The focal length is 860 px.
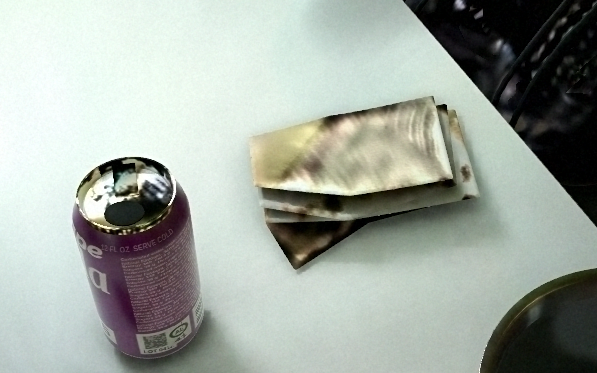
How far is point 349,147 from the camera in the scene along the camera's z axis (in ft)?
2.112

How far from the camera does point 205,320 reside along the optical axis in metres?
0.557

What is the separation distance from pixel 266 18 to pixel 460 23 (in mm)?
203

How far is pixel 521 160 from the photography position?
657 millimetres

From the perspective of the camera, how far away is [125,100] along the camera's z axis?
27.94 inches

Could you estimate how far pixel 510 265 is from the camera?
1.926ft

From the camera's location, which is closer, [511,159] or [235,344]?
[235,344]

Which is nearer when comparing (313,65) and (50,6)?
(313,65)

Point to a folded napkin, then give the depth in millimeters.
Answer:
[345, 147], 644 millimeters

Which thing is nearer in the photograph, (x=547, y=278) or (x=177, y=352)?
(x=177, y=352)

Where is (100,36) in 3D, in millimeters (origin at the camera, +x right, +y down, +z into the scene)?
(-179, -135, 771)

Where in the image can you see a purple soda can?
[127, 214]

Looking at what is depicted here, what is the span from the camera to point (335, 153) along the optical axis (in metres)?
0.637

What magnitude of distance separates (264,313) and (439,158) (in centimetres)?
17.3

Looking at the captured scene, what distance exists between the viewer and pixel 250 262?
590 millimetres

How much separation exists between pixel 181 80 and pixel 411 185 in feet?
0.772

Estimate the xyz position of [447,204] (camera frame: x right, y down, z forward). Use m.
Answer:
(0.108, 0.013, 0.626)

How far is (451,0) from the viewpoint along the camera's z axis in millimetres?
879

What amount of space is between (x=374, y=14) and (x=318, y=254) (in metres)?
0.290
